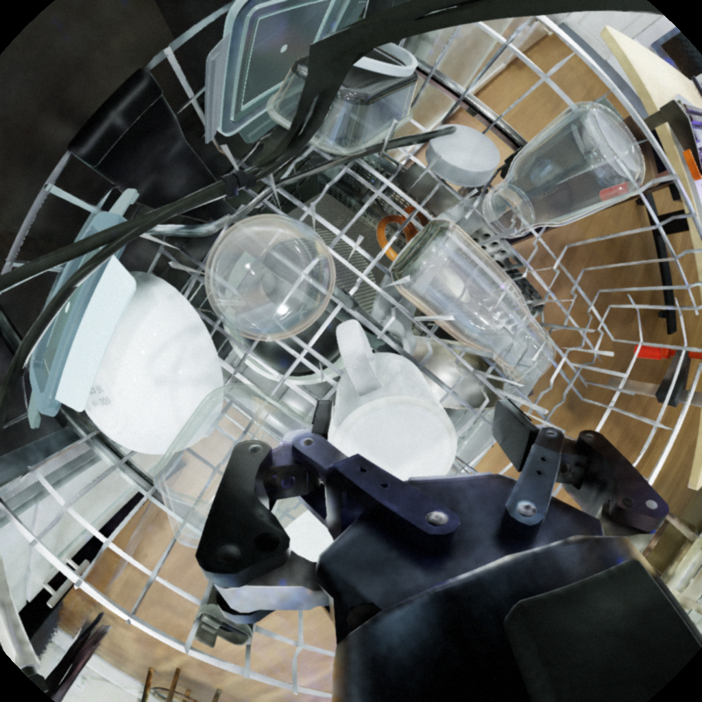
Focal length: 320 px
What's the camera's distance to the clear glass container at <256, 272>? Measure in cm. It's roughly 14.4cm from the lens.
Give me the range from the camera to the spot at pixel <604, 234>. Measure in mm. Looks like 939mm.
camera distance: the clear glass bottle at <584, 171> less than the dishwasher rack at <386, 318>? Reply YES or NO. YES
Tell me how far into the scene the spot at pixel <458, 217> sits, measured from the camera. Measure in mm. It's 320mm away.
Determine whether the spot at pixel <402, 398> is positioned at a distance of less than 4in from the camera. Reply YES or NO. NO
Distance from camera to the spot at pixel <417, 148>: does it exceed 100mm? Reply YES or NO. YES
